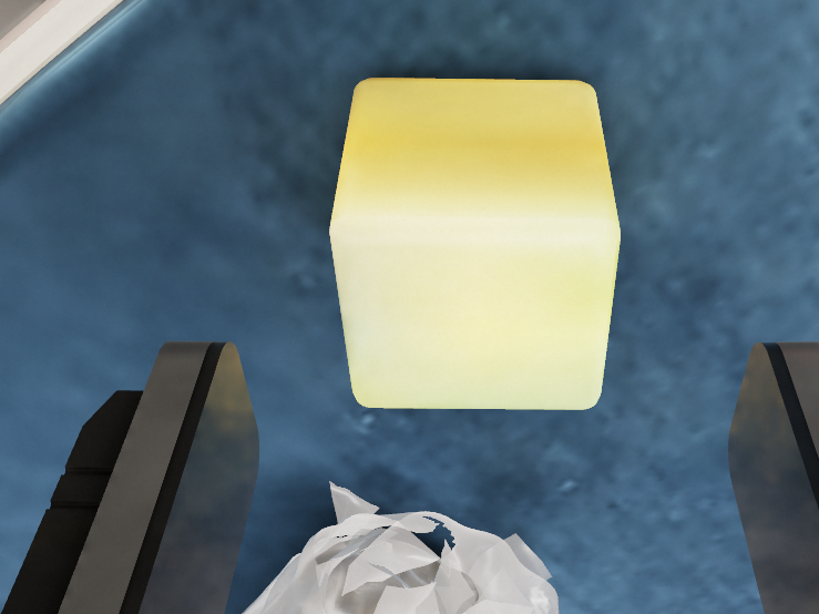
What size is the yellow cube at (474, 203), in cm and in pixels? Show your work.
Real size ≈ 4.7 cm
Opposite edges: (472, 408), (476, 78)
Size in pixels = √((476 − 472)² + (408 − 78)²) = 330 px
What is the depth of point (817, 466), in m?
0.088
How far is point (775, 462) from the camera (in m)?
0.097
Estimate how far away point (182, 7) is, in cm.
13.3
